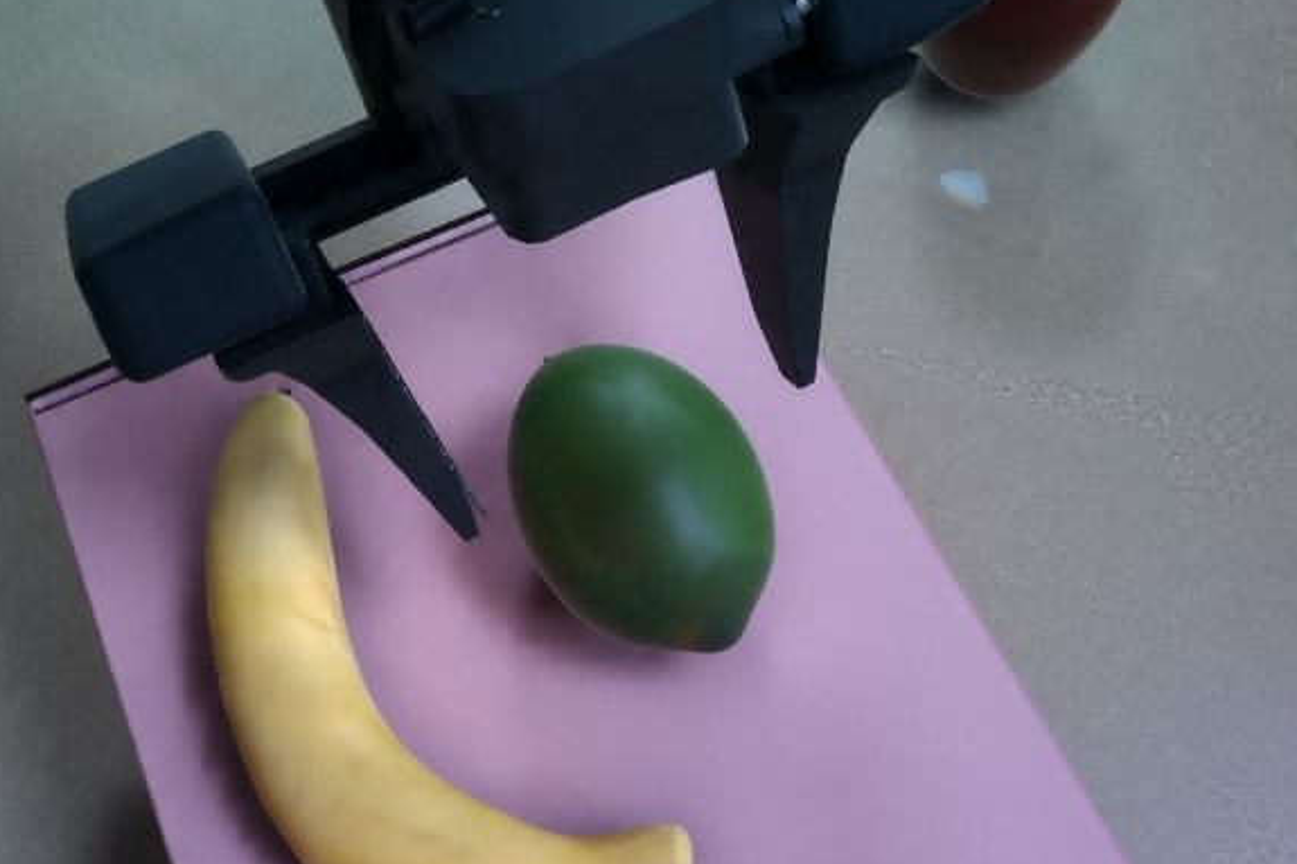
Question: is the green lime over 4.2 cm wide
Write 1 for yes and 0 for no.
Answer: 1

